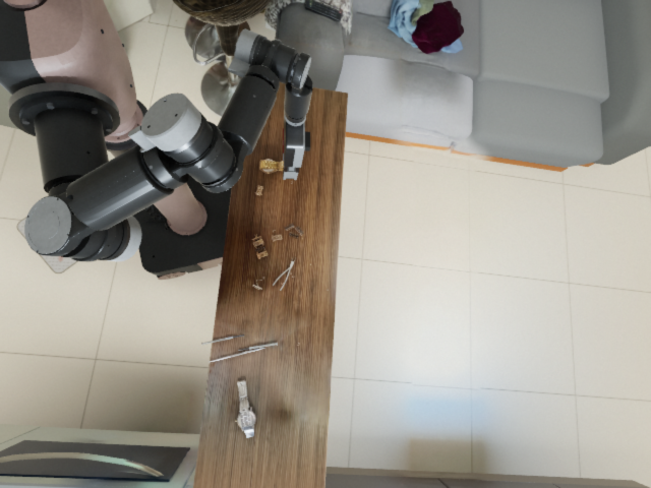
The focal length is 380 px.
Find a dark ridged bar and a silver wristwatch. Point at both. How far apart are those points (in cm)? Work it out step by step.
Dark ridged bar: at (334, 17), depth ~ 173.0 cm
Silver wristwatch: at (249, 416), depth ~ 93.7 cm
Offset in the image plane ~ 146.6 cm
Depth offset = 173.0 - 93.7 = 79.3 cm
Distance = sqrt(offset in the image plane**2 + depth offset**2) = sqrt(146.6**2 + 79.3**2) = 166.7 cm
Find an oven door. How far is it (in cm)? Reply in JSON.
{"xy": [73, 467], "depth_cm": 120.0}
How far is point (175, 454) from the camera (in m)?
1.387
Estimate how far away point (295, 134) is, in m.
0.812
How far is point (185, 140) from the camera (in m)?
0.492
